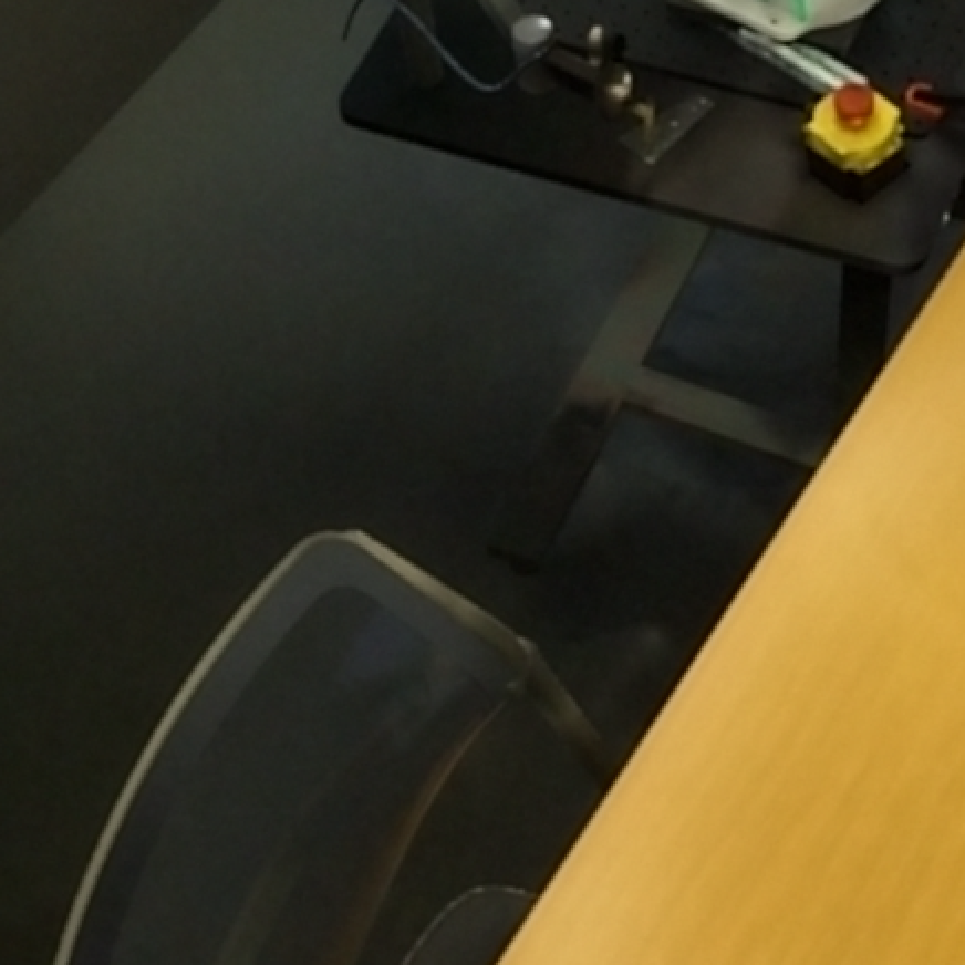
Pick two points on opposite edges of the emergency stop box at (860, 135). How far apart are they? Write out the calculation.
Real size ≈ 10.6 cm
Edge pixels: (810, 176), (894, 108)
Size in the image = √((894 - 810)² + (176 - 108)²) = 108 px
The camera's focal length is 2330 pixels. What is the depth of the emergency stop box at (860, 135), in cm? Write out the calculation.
Depth = focal length · real size / size in the image = 2330 · 10.6 / 108 = 228.7 cm
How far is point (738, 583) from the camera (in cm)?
304.8
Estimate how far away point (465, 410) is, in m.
3.240
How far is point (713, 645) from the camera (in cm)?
185.4
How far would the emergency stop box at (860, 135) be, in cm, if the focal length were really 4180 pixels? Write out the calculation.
Depth = focal length · real size / size in the image = 4180 · 10.6 / 108 = 410.3 cm
